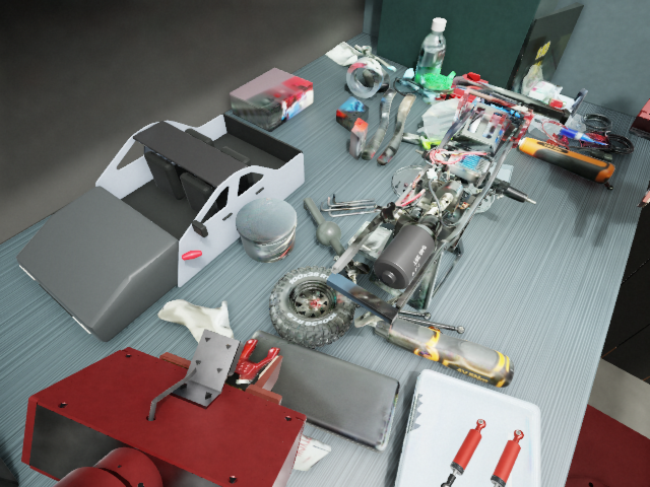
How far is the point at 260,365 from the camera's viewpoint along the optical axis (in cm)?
38.8

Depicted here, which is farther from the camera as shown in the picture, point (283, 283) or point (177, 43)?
point (177, 43)

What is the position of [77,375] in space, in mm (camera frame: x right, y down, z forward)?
(-152, 81, 232)

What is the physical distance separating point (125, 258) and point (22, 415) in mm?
182

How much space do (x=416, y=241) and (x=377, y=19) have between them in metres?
0.840

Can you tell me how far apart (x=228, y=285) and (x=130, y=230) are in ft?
0.434

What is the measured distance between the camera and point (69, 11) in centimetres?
45.7

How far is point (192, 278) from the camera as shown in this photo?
0.490 m

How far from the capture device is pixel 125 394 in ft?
0.743

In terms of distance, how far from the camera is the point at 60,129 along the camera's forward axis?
0.511 meters

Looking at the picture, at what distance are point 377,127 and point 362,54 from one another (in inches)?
11.50

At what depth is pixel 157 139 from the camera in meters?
0.508

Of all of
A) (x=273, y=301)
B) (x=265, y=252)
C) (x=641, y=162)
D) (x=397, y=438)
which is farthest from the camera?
(x=641, y=162)

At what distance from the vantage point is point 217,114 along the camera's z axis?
0.724 meters

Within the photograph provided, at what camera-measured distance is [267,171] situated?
51.5 centimetres

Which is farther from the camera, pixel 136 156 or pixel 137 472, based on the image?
pixel 136 156

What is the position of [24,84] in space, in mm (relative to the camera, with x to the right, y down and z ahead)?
(-362, -192, 455)
